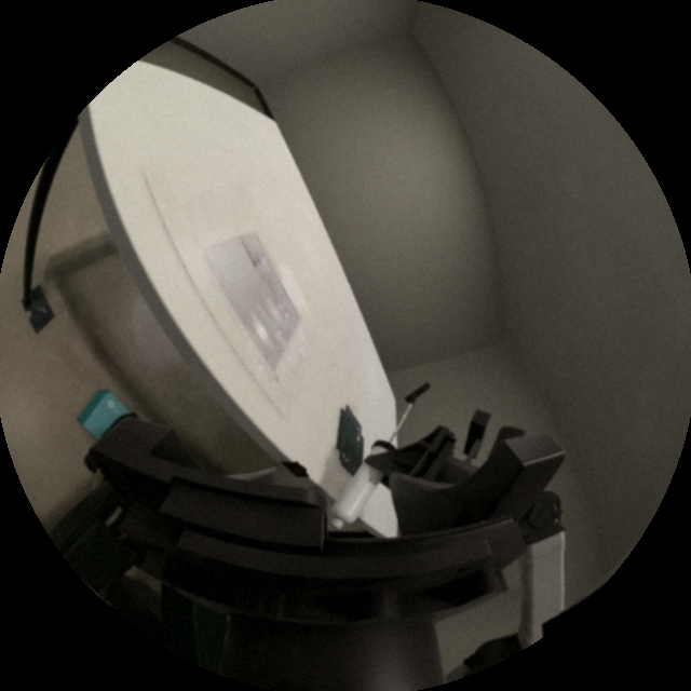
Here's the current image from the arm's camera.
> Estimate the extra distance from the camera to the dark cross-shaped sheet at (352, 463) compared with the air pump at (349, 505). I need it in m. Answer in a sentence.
That's about 0.210 m.
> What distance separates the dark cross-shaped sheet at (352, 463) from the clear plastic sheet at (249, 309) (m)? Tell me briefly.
Around 0.375 m.
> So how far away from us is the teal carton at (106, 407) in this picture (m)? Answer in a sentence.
Its depth is about 0.486 m.
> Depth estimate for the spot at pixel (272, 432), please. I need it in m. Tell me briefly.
0.281 m from the camera.
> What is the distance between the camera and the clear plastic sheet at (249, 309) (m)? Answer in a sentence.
Its depth is about 0.299 m.
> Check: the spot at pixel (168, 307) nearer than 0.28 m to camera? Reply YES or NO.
YES
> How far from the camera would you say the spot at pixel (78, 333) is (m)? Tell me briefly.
Maybe 0.451 m.
